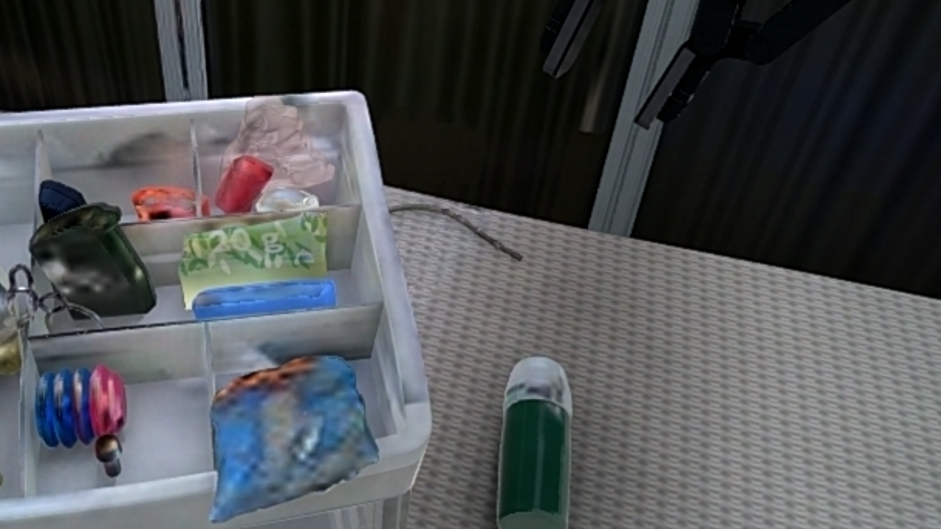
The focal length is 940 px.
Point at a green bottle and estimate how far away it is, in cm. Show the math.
Pixel: (526, 455)
Endpoints: (498, 470), (570, 473)
Size in the image = sqrt((570 - 498)^2 + (473 - 470)^2) = 72 px
Physical size: about 3.8 cm
Depth = focal length * physical size / size in the image = 940 * 3.8 / 72 = 49.6 cm
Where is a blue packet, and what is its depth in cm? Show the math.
Pixel: (290, 424)
Endpoints: (215, 453), (365, 410)
Size in the image = sqrt((365 - 215)^2 + (453 - 410)^2) = 156 px
Physical size: about 4.7 cm
Depth = focal length * physical size / size in the image = 940 * 4.7 / 156 = 28.3 cm
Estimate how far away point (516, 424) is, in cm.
51.5
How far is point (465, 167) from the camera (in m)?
0.95
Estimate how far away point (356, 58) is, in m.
0.86
